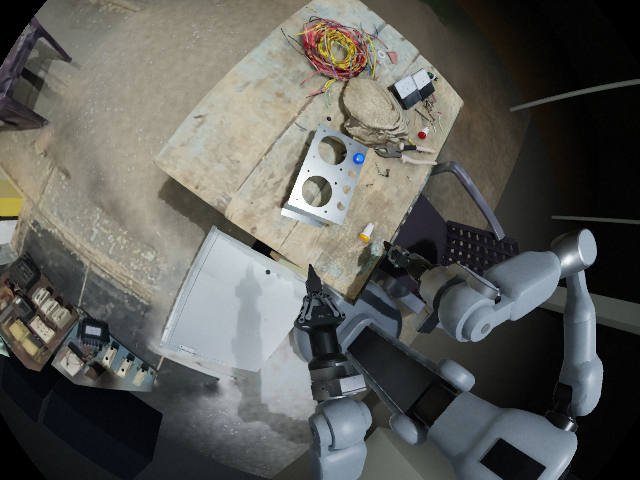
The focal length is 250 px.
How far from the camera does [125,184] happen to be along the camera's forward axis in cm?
101.4

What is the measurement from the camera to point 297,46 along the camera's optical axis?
1.817 feet

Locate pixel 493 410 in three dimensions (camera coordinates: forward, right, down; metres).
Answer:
(0.396, 0.414, 0.406)

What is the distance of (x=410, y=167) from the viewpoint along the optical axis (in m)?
0.699

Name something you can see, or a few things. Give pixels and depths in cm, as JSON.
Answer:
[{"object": "ammeter", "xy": [419, 77], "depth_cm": 62.6}, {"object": "pink handled pliers", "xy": [401, 148], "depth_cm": 66.1}, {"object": "voltmeter", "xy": [401, 91], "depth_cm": 61.5}]

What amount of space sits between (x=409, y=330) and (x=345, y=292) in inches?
50.77

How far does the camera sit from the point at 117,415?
0.819m

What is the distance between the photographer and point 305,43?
1.801ft

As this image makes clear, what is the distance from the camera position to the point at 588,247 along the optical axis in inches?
12.23

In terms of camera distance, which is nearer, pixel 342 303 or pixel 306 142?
pixel 306 142

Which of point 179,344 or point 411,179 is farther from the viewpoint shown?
point 179,344

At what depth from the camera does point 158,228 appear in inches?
43.32

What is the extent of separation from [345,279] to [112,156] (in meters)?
1.341

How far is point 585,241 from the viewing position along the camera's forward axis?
0.314 meters

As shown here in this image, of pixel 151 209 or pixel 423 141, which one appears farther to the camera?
pixel 151 209

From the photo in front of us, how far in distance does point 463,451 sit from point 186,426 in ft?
5.496

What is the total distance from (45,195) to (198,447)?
195.3cm

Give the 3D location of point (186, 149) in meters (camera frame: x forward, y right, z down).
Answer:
(0.498, -0.309, -0.210)
